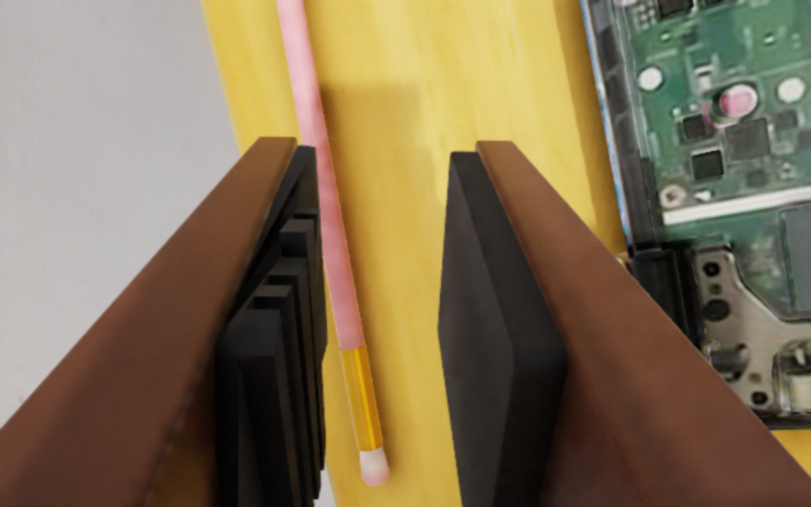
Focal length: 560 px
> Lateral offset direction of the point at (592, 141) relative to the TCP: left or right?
right
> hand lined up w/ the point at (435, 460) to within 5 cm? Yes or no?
No
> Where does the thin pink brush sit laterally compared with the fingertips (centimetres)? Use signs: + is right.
-0.6
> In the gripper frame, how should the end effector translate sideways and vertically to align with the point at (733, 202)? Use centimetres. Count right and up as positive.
[+6.8, -1.2]
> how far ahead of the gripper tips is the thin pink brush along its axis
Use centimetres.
5.3
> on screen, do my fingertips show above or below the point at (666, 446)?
Above
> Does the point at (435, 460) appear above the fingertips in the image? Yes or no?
No
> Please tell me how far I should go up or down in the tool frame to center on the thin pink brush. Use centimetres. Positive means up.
-10.3
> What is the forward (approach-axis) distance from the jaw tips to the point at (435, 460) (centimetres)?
5.3
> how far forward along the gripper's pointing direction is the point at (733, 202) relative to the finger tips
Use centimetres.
3.8
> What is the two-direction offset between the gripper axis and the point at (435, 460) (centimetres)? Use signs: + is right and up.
[+1.3, -10.2]
